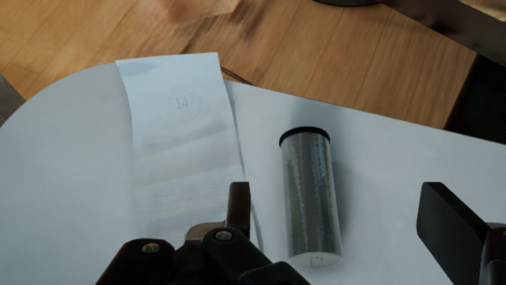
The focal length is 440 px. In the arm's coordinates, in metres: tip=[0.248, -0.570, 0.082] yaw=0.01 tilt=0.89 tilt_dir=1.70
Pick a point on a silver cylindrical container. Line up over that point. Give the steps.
Silver cylindrical container: pixel (308, 201)
Going straight down, the gripper lands at: (328, 278)
Offset right in the picture: about -0.008 m
Offset up in the picture: about 0.035 m
Picture right, in the arm's axes = (cos(yaw), sin(yaw)) = (cos(0.01), sin(0.01)) = (1.000, 0.010)
Picture up, in the arm's axes = (-sin(yaw), cos(yaw)) = (-0.010, 1.000)
Move = offset right * picture right + offset up * picture up = -0.008 * (1.000, 0.010) + 0.035 * (-0.010, 1.000) = (-0.008, 0.035) m
New position = tip + move = (0.248, -0.570) + (-0.008, 0.035) = (0.240, -0.535) m
Distance to move = sqrt((-0.008)^2 + 0.035^2) = 0.036 m
Already lined up (within 0.02 m)? 0.036 >= 0.02, so no
